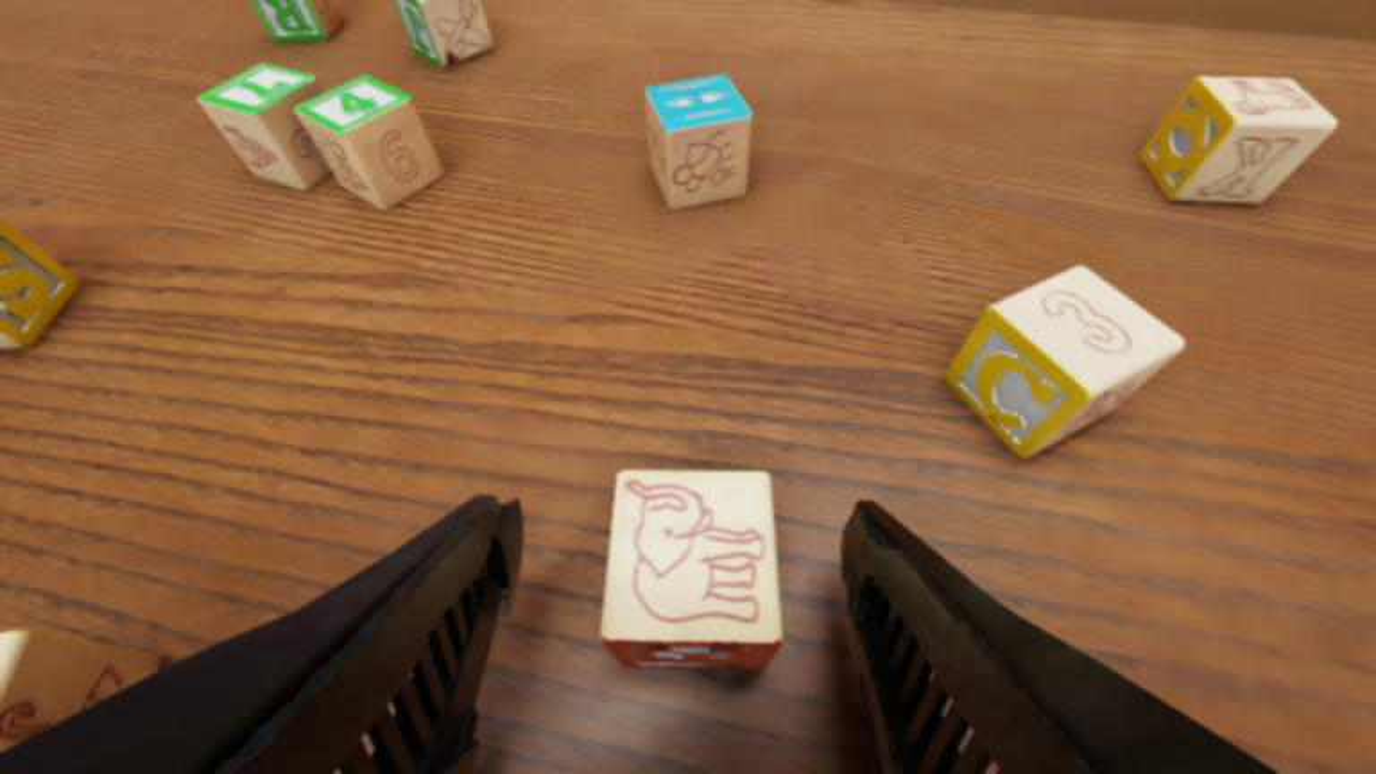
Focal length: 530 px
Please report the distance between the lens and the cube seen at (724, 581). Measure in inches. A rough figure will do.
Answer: 4 inches
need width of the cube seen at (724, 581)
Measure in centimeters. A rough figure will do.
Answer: 3 centimeters
